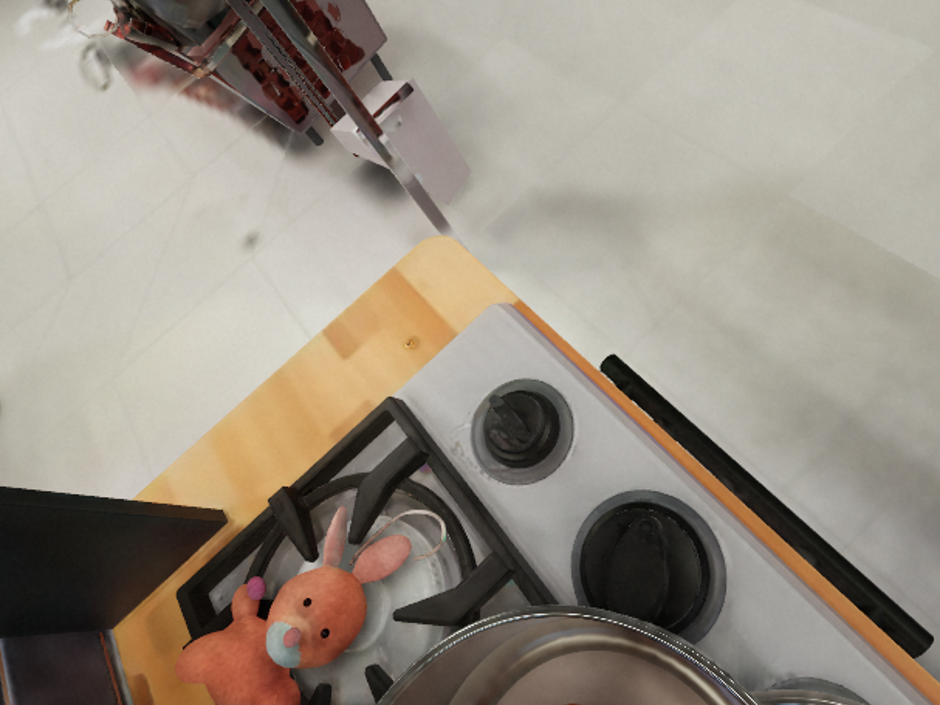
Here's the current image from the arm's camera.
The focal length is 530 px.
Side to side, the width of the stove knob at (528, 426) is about 1.4 inches.
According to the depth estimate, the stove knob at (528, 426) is 9.2 inches from the camera.
